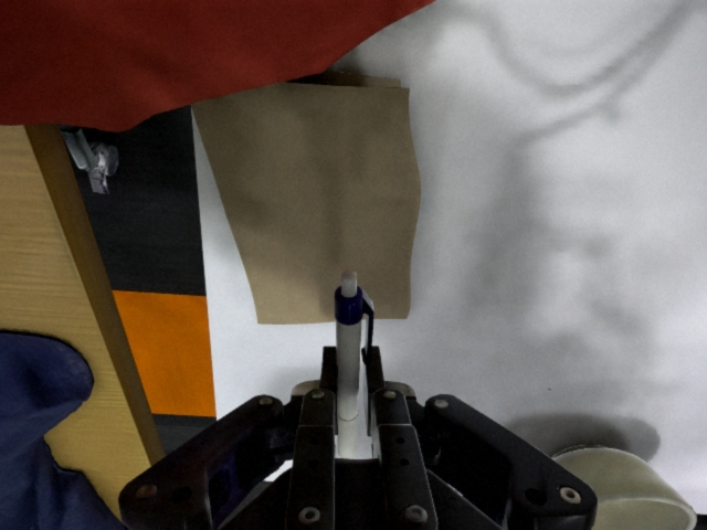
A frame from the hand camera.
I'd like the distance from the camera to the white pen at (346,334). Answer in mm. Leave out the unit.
172
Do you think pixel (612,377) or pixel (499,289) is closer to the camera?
pixel (499,289)
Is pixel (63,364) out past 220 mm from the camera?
yes
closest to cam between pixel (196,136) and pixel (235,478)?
pixel (235,478)
